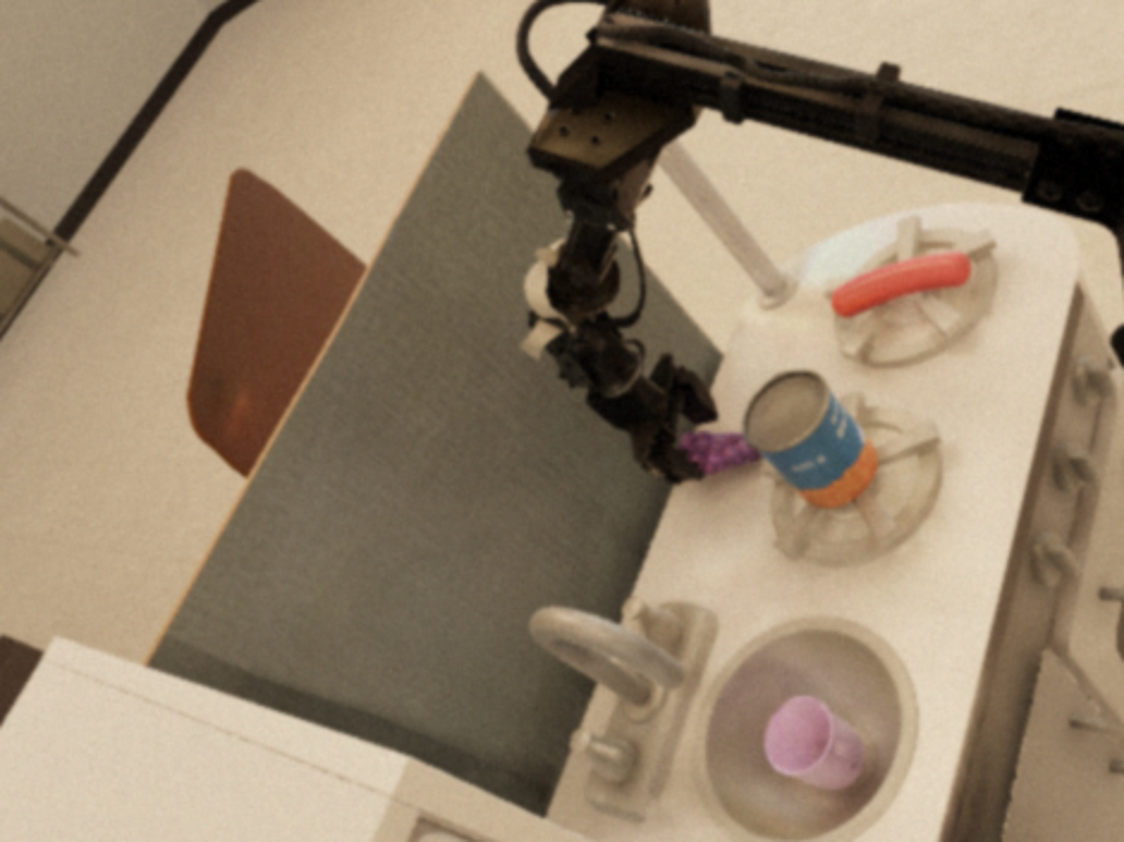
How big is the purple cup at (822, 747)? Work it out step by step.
Physical size ≈ 6.7 cm
Opposite edges: (770, 721), (863, 767)
Apparent size = √((863 - 770)² + (767 - 721)²) = 104 px
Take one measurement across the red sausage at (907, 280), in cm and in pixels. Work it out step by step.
Physical size ≈ 10.5 cm
Opposite edges: (832, 302), (970, 262)
Apparent size = √((970 - 832)² + (302 - 262)²) = 144 px
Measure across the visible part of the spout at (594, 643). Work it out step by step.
Physical size ≈ 9.3 cm
Opposite edges: (541, 610), (669, 691)
Apparent size = √((669 - 541)² + (691 - 610)²) = 151 px
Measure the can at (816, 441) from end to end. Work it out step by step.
Physical size ≈ 10.1 cm
Opposite edges: (760, 385), (865, 490)
Apparent size = √((865 - 760)² + (490 - 385)²) = 148 px
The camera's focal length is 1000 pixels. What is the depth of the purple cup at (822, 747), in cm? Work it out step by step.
Distance = focal length · physical size / apparent size = 1000 · 6.7 / 104 = 64.4 cm
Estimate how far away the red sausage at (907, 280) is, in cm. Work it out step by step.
Distance = focal length · physical size / apparent size = 1000 · 10.5 / 144 = 72.9 cm
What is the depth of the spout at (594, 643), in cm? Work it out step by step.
Distance = focal length · physical size / apparent size = 1000 · 9.3 / 151 = 61.6 cm
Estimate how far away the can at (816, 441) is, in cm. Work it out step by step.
Distance = focal length · physical size / apparent size = 1000 · 10.1 / 148 = 68.2 cm
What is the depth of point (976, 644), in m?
0.606
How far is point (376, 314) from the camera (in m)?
0.681
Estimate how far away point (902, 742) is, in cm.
60.1
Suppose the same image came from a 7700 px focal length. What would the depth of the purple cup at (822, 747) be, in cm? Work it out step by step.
Distance = focal length · physical size / apparent size = 7700 · 6.7 / 104 = 496.1 cm
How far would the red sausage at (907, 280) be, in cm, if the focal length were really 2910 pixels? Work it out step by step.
Distance = focal length · physical size / apparent size = 2910 · 10.5 / 144 = 212.2 cm
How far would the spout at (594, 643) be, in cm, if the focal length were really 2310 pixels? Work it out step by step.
Distance = focal length · physical size / apparent size = 2310 · 9.3 / 151 = 142.3 cm
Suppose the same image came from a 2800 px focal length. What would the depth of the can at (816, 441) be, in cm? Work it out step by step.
Distance = focal length · physical size / apparent size = 2800 · 10.1 / 148 = 191.1 cm
